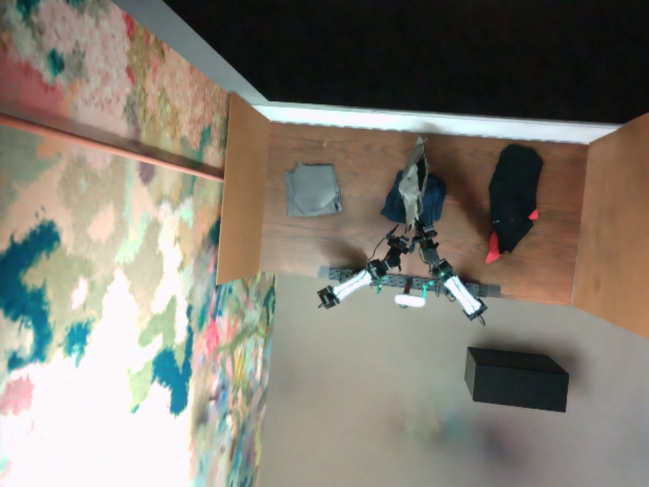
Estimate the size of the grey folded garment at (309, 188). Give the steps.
Real size ≈ 28.1 cm
Endpoints: (286, 190), (338, 186)
Size in the image = √((338 - 286)² + (190 - 186)²) = 52 px
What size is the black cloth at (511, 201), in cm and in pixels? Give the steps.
Real size ≈ 52.6 cm
Endpoints: (503, 252), (520, 147)
Size in the image = √((520 - 503)² + (252 - 147)²) = 106 px
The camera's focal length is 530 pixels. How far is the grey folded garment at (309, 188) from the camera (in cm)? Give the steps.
Depth = focal length × real size / size in the image = 530 × 28.1 / 52 = 286.4 cm
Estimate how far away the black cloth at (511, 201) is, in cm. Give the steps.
Depth = focal length × real size / size in the image = 530 × 52.6 / 106 = 263.0 cm
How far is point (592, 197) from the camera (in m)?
2.472
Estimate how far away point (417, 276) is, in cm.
272.5
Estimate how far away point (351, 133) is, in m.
2.756
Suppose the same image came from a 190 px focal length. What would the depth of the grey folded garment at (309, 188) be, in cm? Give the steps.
Depth = focal length × real size / size in the image = 190 × 28.1 / 52 = 102.7 cm
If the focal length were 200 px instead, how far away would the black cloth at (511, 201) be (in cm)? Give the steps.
Depth = focal length × real size / size in the image = 200 × 52.6 / 106 = 99.2 cm
